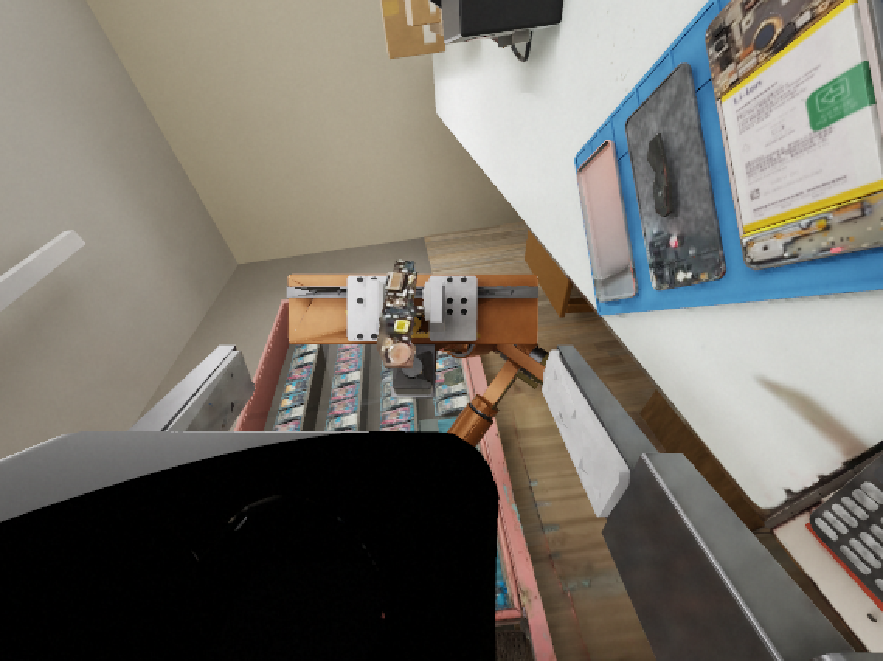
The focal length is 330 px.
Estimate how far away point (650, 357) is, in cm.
33.2
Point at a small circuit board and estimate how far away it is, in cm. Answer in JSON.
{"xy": [404, 273], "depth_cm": 13.2}
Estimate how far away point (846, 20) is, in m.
0.150
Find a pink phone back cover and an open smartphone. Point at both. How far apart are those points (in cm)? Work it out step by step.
Pink phone back cover: pixel (601, 191), depth ≈ 36.3 cm
Open smartphone: pixel (824, 152), depth ≈ 16.5 cm
Difference across the image ≈ 6.3 cm
Depth difference = 36.3 - 16.5 = 19.8 cm
Distance = sqrt(difference across the image^2 + depth difference^2) = sqrt(6.3^2 + 19.8^2) = 20.8 cm
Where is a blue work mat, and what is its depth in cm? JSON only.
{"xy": [781, 280], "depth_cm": 20.0}
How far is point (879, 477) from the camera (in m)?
0.160
